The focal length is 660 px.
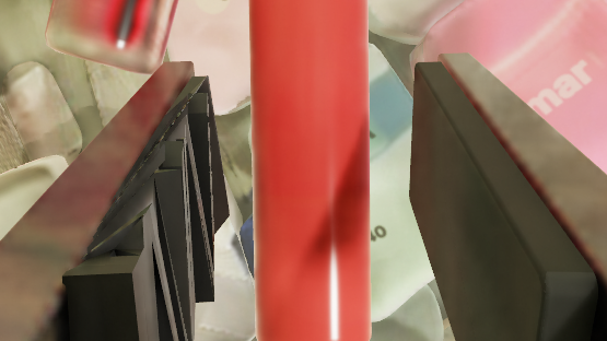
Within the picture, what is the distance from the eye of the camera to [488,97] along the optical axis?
65 millimetres

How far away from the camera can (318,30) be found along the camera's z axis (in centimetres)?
8.5

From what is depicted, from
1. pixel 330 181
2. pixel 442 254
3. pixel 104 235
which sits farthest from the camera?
pixel 330 181

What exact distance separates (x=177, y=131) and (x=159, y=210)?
10 millimetres

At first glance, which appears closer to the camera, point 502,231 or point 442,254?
point 502,231

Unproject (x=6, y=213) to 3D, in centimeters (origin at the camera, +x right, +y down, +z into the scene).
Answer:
(-4.0, 0.6, 8.8)

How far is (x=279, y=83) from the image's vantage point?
0.285ft

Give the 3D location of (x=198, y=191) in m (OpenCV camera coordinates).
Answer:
(-0.011, 0.002, 0.067)

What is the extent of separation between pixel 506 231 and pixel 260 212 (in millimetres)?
50

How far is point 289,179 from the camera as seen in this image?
0.287 feet

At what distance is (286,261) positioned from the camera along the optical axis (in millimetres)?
89

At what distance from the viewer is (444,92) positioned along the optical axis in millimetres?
69

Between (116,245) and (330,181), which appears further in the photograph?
(330,181)

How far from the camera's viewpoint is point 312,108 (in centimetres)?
8.6

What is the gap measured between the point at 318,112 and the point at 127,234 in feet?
0.15

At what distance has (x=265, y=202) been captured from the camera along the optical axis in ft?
0.30

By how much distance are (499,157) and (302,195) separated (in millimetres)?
38
